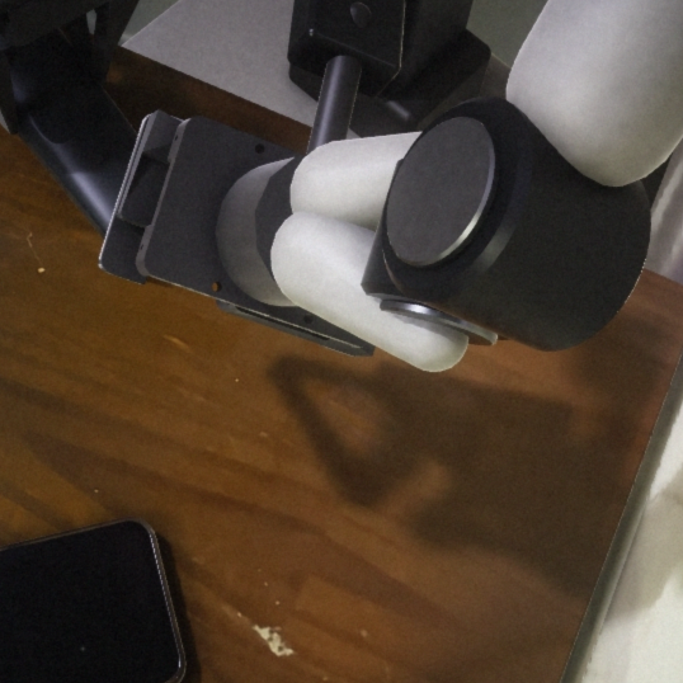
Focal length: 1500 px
measured depth of point x=432, y=149: 442 mm
nearer item, point x=645, y=230 vs point x=67, y=575: point x=645, y=230
point x=173, y=419 → point x=67, y=575 length: 96 mm
